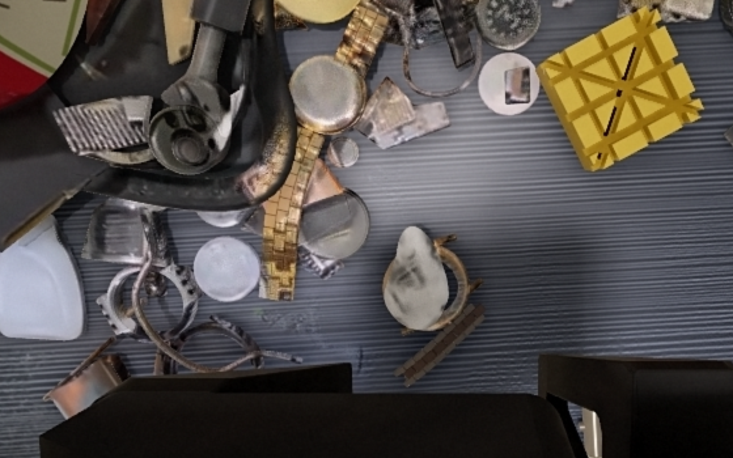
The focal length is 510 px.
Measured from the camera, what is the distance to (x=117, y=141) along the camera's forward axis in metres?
0.223

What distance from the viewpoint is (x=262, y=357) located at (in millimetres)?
250

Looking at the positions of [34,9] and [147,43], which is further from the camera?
[147,43]

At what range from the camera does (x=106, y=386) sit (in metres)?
0.256

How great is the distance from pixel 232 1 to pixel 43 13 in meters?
0.066

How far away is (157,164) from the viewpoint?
0.740 ft

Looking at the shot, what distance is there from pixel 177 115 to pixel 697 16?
213 millimetres

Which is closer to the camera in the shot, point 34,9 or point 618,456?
point 618,456

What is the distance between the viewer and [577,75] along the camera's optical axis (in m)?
0.193

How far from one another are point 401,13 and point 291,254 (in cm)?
11.3

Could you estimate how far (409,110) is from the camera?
217 millimetres

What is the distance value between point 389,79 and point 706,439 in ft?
0.590

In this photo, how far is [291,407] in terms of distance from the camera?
78mm

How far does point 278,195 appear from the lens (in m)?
0.228

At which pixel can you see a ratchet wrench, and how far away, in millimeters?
(193, 106), 206 millimeters

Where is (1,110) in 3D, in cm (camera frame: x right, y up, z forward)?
(-14.0, 4.9, 23.4)

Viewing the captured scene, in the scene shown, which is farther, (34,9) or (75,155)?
(75,155)

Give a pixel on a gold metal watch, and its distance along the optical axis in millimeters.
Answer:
(343,96), 214 millimeters

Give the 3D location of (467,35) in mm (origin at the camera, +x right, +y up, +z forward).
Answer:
(44, 81, 203)
